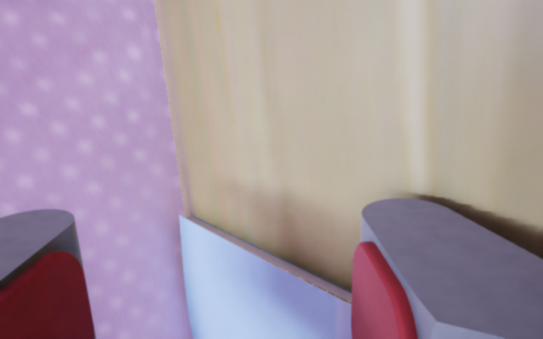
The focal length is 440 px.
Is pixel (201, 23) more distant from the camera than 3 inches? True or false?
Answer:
true
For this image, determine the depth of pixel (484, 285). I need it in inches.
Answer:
Roughly 2.6 inches from the viewpoint.
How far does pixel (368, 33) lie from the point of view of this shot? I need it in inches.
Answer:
I'd estimate 4.2 inches.
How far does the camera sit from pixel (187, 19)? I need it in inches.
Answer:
The depth is 6.1 inches.
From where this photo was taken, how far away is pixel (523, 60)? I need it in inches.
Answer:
I'd estimate 3.3 inches.
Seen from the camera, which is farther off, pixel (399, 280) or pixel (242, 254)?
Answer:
Pixel (242, 254) is farther.
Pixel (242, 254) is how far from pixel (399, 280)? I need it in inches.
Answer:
Looks like 3.6 inches.
